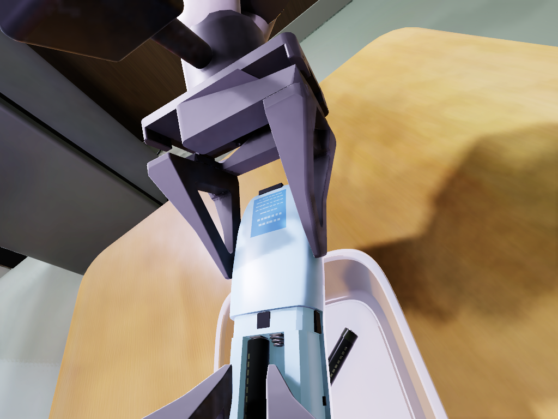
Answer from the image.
Q1. Is pixel (154, 172) farther from the camera than the black battery at (338, 358), or is it the other way around?
A1. The black battery at (338, 358)

Q2. What depth would a depth sensor at the camera report for pixel (437, 359)? (in centimetres) Round it.
A2. Around 15 centimeters

Q3. Can you measure pixel (154, 172) to pixel (269, 332)? (in centimetres) Round it.
A3. Around 10 centimeters

Q4. Checking: how far is pixel (382, 179) from my camera right now? (in centimetres) Round it.
A4. Around 23 centimeters

Q5. Please report the distance between the lens and pixel (269, 332). (in centimetres) Round it.
A5. Around 11 centimeters

Q6. When you look at this photo, can you tell me which of the two, pixel (298, 177) or pixel (30, 321), is positioned farther away from the camera that took it?
A6. Pixel (30, 321)

Q7. Checking: how far is pixel (557, 401) from my camera right now? (in centimetres) Round it.
A7. Around 12 centimeters

Q8. What is the Euclidean distance between the black battery at (338, 358) and pixel (382, 179)? (in centimetres) Round it.
A8. Around 15 centimeters

